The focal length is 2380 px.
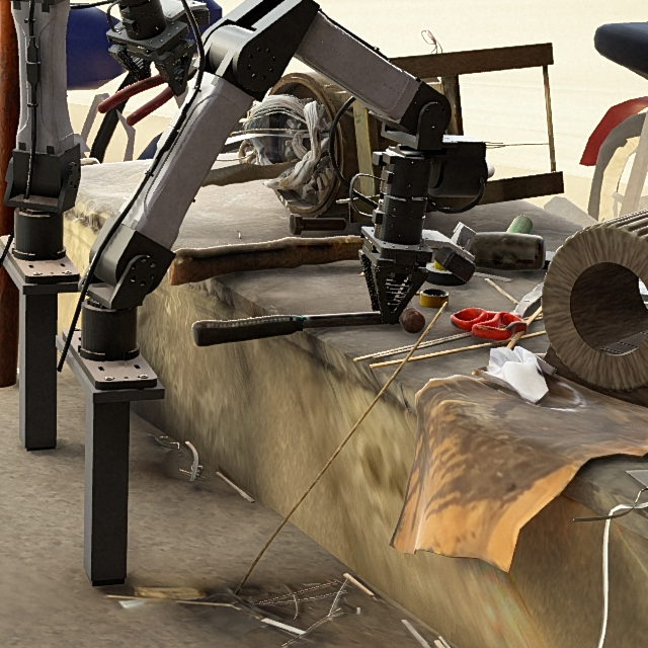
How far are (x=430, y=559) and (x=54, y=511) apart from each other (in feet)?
1.743

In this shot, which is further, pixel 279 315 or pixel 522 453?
pixel 279 315

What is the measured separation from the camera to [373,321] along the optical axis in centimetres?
287.3

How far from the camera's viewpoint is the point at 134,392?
2.593 m

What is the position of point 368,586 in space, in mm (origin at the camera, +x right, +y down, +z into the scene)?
(51, 305, 2768)

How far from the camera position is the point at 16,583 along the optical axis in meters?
2.740

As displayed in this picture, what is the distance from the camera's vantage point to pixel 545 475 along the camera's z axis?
7.936 feet

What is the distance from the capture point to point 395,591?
2.730 meters

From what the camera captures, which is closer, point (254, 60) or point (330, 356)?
point (254, 60)

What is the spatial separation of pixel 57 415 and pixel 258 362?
40.4 centimetres

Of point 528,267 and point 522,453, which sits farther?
point 528,267

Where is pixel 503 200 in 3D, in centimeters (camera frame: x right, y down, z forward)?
(25.2, -17.3, 334.8)

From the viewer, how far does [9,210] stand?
10.791ft

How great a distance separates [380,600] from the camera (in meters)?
2.733

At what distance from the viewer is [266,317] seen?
284.9cm

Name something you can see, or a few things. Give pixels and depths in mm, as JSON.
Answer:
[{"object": "dark metal bolt", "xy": [310, 224], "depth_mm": 3278}, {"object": "wooden club", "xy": [185, 262], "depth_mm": 3025}, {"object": "red-handled scissors", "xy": [481, 317], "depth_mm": 2870}, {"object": "crumpled white paper", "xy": [508, 367], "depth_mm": 2629}, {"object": "green handled mallet", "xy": [489, 246], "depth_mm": 3129}, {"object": "irregular orange-brown sheet", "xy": [465, 438], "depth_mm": 2518}]

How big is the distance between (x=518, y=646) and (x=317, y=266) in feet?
2.509

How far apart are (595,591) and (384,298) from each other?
1.857 feet
